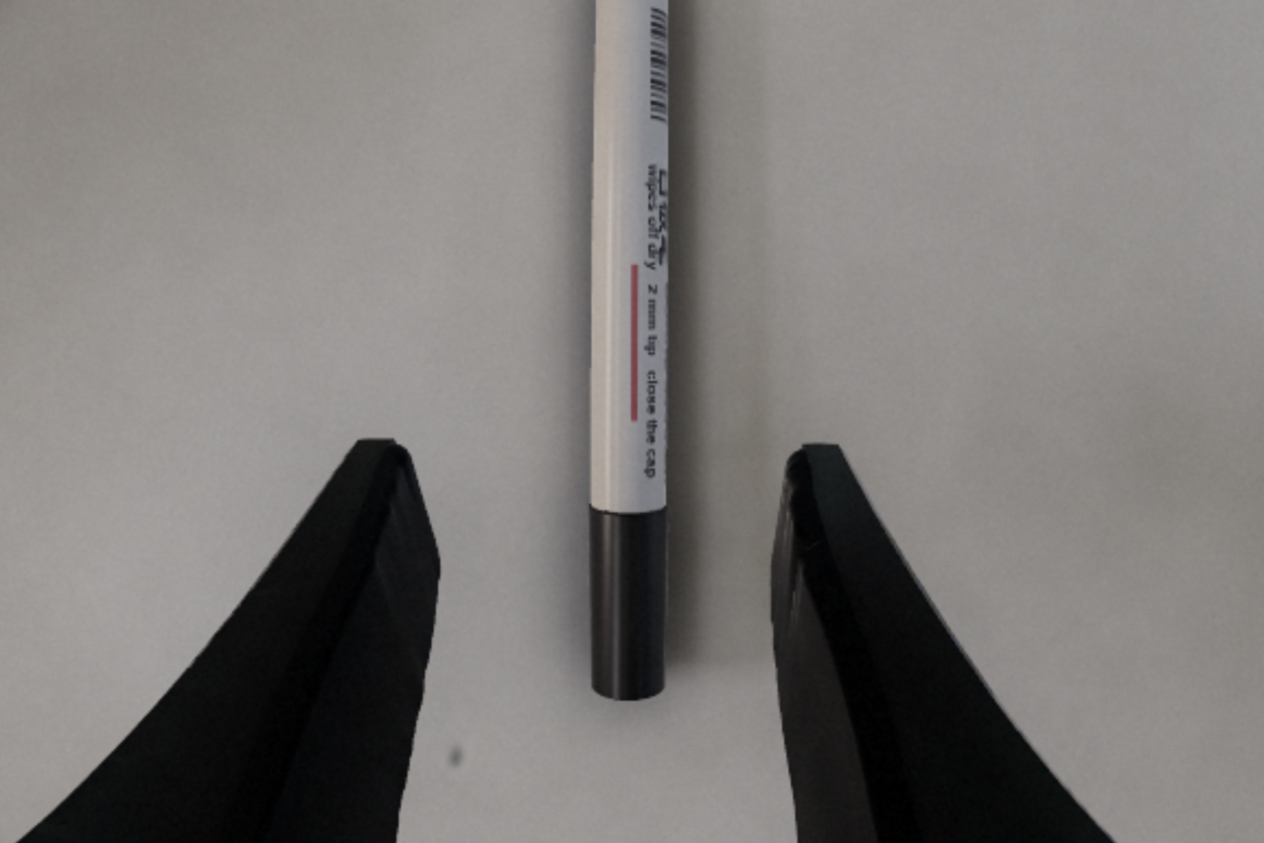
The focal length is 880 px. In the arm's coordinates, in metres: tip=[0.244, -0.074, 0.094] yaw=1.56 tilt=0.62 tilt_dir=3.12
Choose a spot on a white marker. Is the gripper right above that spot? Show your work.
White marker: pixel (621, 185)
Where the gripper would land: (616, 429)
Gap right in the image ≈ 0.002 m
Gap up in the image ≈ 0.041 m
Image right, in the arm's axes = (cos(yaw), sin(yaw)) = (cos(1.56), sin(1.56)) = (0.011, 1.000)
Image up, in the arm's axes = (-sin(yaw), cos(yaw)) = (-1.000, 0.011)
Move = gap right * image right + gap up * image up = 0.002 * (0.011, 1.000) + 0.041 * (-1.000, 0.011) = (-0.041, 0.002) m
Target = tip + move = (0.244, -0.074) + (-0.041, 0.002) = (0.203, -0.072) m
Distance to move = sqrt((-0.041)^2 + 0.002^2) = 0.041 m
Lined up (within 0.02 m)? 0.041 >= 0.02, so no
